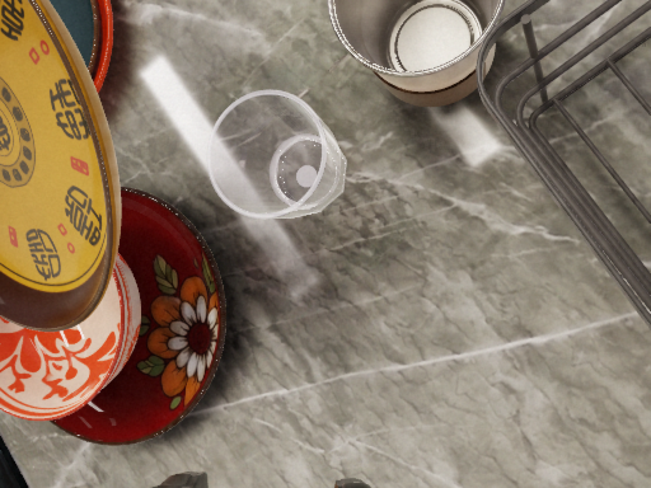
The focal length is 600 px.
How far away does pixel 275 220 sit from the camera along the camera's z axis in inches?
14.30

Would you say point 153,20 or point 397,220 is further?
point 153,20

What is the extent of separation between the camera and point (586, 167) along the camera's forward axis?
31.4 centimetres

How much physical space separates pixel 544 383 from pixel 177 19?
1.019ft

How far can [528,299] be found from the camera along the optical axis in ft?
1.052

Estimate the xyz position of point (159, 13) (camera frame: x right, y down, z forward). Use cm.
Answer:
(-10.8, -15.0, 39.0)

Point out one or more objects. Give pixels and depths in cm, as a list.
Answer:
- black wire dish rack [561,186]: 24.3 cm

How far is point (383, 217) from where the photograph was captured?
1.129ft

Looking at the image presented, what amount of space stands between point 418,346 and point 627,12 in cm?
20.7

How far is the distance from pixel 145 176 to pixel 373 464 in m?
0.228

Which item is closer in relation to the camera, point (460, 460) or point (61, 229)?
point (61, 229)

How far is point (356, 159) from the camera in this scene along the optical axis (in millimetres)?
350

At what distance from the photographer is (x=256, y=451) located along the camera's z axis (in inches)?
14.31

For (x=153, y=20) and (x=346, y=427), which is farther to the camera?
(x=153, y=20)

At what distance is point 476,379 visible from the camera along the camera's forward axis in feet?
1.074

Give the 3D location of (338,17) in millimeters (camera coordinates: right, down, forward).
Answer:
(6, -103, 273)

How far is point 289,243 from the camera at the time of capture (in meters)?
0.360

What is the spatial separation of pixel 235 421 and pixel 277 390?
1.34 inches
